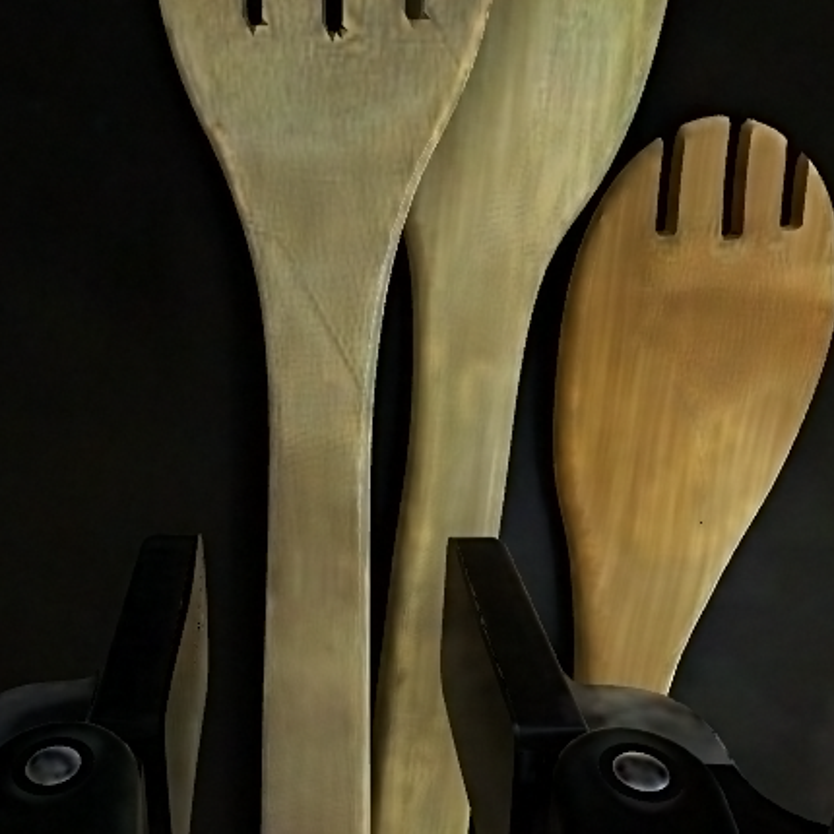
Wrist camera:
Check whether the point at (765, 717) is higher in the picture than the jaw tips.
No.
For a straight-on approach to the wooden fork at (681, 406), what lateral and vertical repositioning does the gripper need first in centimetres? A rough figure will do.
The move is 7 centimeters right and 0 centimeters up.
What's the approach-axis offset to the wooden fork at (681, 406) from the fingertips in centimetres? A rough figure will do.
About 7 centimeters, forward only.
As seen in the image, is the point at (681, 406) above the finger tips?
Yes.
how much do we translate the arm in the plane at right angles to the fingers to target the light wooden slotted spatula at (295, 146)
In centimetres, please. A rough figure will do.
Slide 0 centimeters left and 5 centimeters up.
